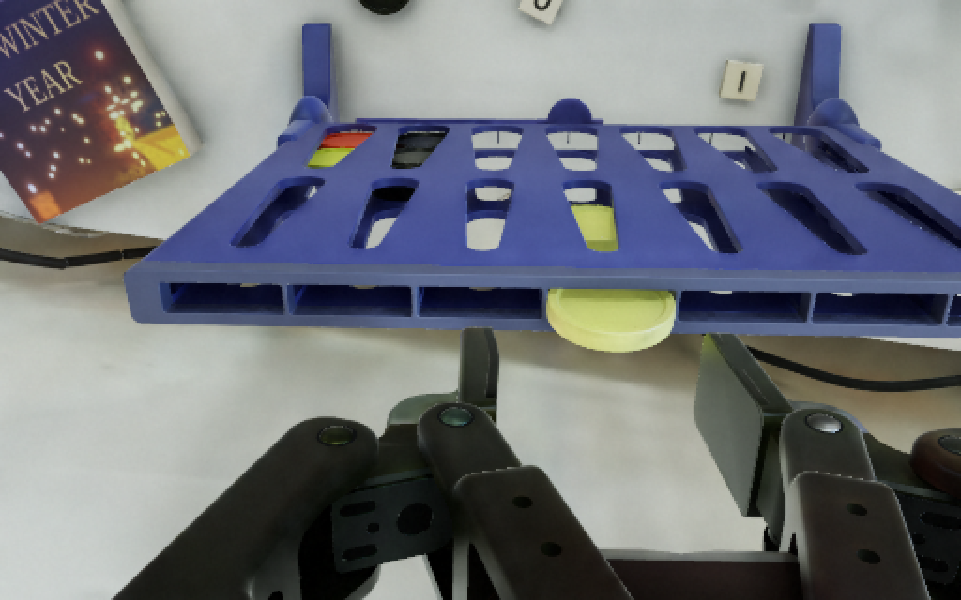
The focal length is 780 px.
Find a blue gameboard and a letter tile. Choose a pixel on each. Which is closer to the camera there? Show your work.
Blue gameboard: pixel (858, 224), depth: about 24.2 cm
Letter tile: pixel (738, 79), depth: about 41.2 cm
Compare the depths: 24.2 < 41.2
Closer: blue gameboard
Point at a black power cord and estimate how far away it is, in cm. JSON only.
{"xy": [931, 381], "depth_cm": 47.1}
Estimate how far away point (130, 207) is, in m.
0.463
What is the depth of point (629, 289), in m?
0.211
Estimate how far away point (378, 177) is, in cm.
29.3
